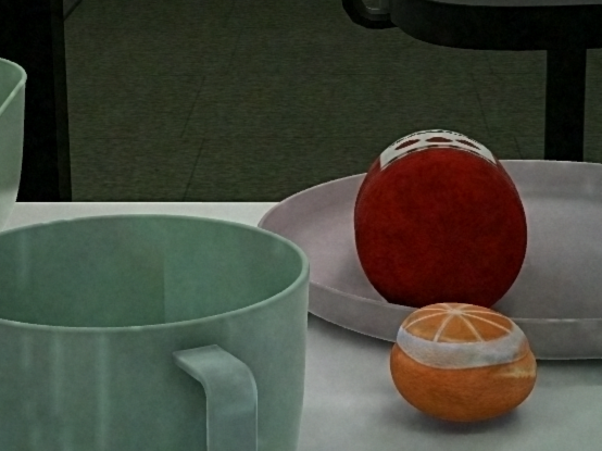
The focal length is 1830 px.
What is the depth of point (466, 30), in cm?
224.2
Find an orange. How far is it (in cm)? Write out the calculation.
Location: (487, 365)
Endpoints: (390, 362), (535, 362)
Span in the image = 535 - 390 = 145 px
True span: about 5.6 cm
Distance from the camera = focal length * true span / span in the image = 1830 * 5.6 / 145 = 70.7 cm
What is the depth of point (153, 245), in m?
0.68
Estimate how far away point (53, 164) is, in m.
1.73
